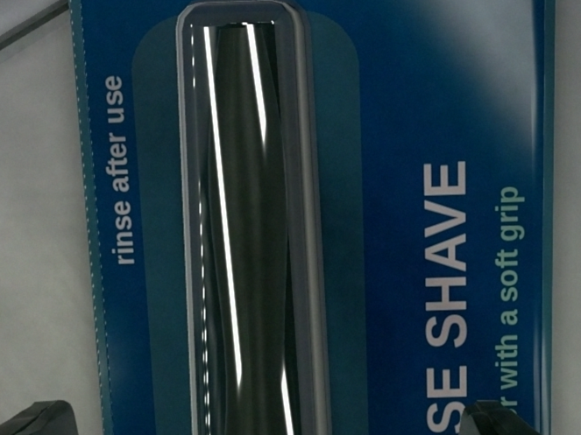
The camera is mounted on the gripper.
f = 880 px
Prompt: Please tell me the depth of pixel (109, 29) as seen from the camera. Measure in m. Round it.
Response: 0.19

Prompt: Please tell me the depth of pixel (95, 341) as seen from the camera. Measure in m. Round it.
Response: 0.21

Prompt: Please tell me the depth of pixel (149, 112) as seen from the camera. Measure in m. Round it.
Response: 0.19

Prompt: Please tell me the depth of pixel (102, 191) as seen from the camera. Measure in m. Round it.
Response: 0.20

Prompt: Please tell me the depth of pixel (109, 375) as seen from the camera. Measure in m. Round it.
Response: 0.21

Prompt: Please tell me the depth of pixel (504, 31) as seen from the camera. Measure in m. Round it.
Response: 0.19

